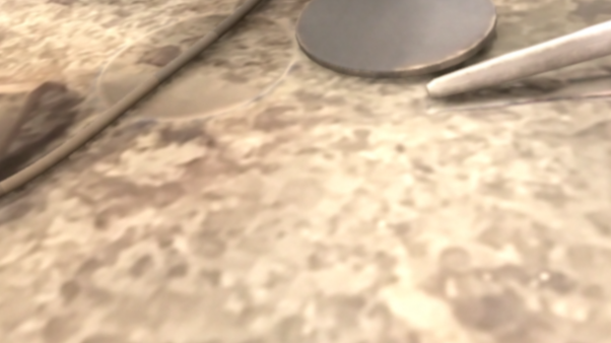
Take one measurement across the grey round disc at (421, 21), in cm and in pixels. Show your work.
Physical size ≈ 11.4 cm
Opposite edges: (295, 30), (496, 16)
Size in pixels = sqrt((496 - 295)^2 + (30 - 16)^2) = 201 px
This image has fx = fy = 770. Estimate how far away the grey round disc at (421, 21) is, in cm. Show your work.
Depth = focal length * physical size / size in pixels = 770 * 11.4 / 201 = 43.7 cm
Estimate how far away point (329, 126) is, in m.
0.37
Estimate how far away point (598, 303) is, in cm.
26.7
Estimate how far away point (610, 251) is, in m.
0.28
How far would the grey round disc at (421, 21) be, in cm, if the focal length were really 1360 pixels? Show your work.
Depth = focal length * physical size / size in pixels = 1360 * 11.4 / 201 = 77.1 cm
